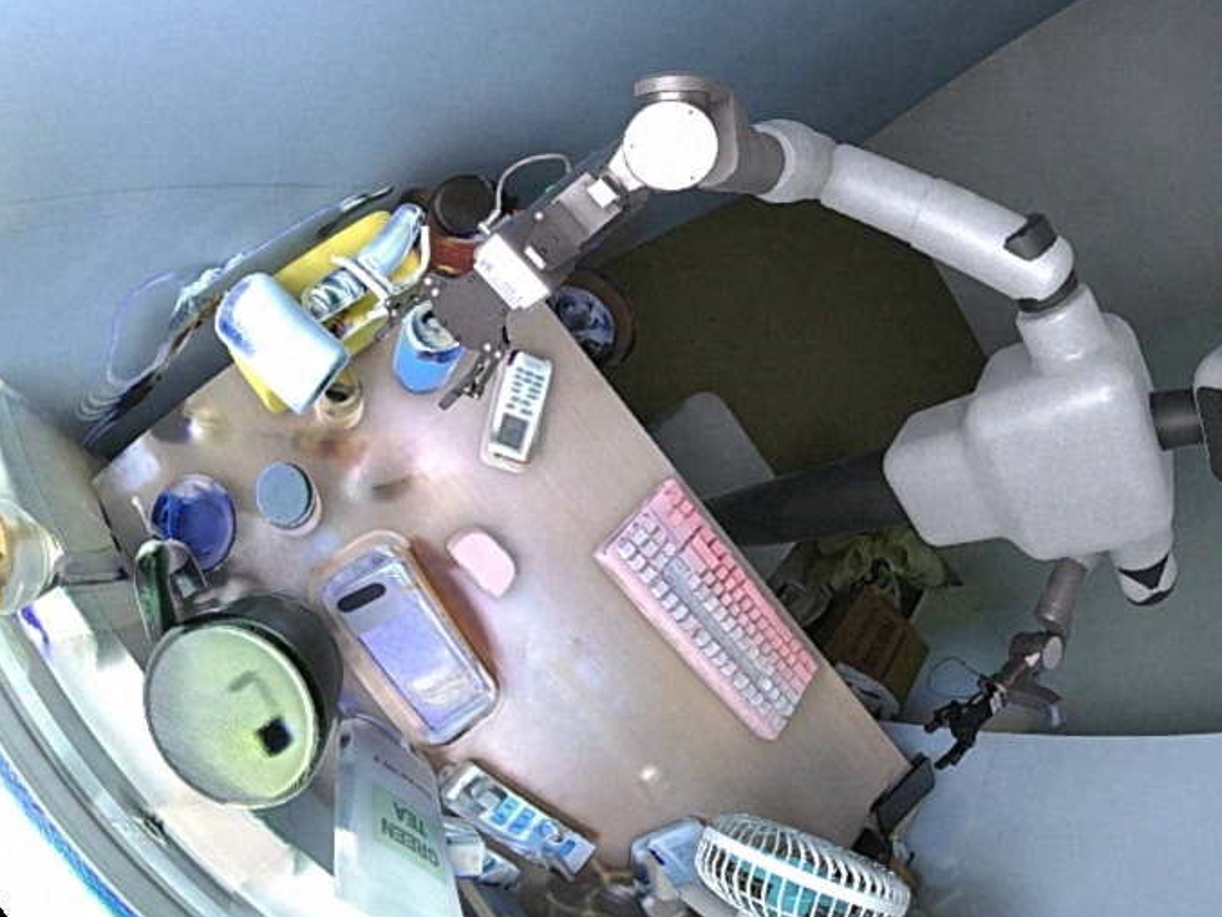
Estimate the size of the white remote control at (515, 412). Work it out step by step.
True size ~ 13.4 cm
Edges: (503, 468), (529, 353)
Apparent size = sqrt((529 - 503)**2 + (468 - 353)**2) = 118 px
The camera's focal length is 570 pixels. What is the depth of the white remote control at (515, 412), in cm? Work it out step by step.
Depth = focal length * true size / apparent size = 570 * 13.4 / 118 = 64.7 cm
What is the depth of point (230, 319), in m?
0.340
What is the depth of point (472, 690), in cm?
49.3
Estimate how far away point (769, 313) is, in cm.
200.0
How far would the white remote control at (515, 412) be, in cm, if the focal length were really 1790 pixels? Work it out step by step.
Depth = focal length * true size / apparent size = 1790 * 13.4 / 118 = 203.3 cm
